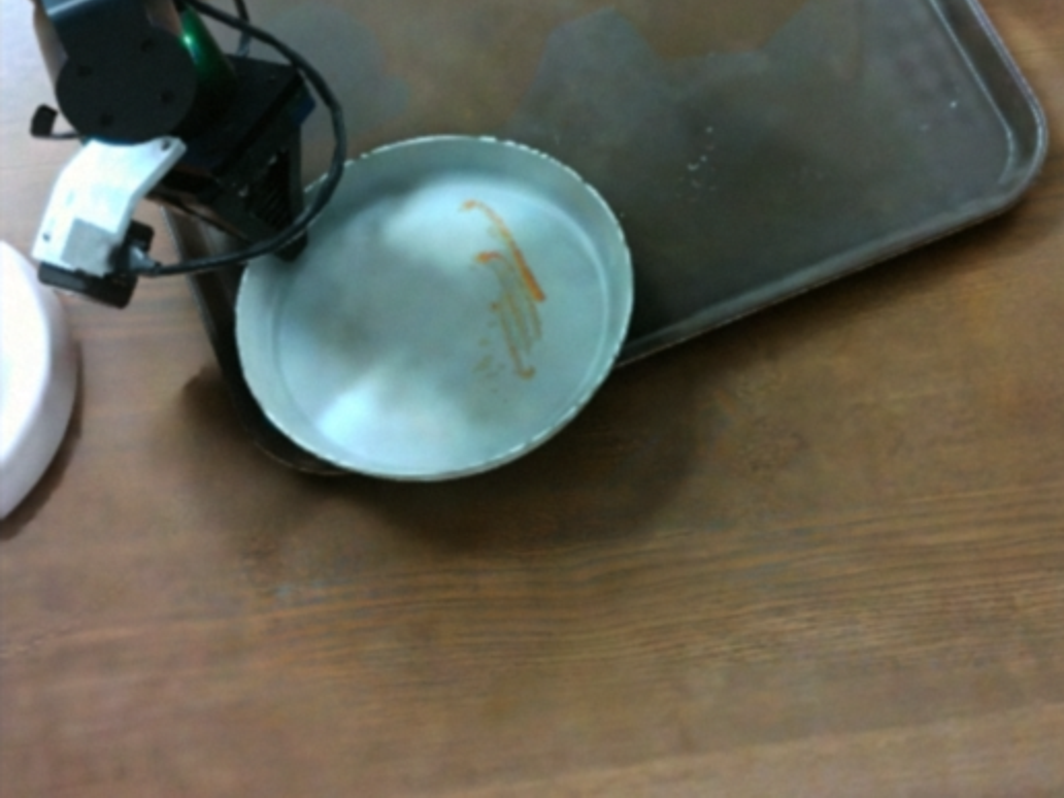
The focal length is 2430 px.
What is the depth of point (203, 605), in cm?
109.1
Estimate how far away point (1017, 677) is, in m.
1.06
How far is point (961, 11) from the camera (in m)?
1.20
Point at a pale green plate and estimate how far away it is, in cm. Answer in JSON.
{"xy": [467, 287], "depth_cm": 114.3}
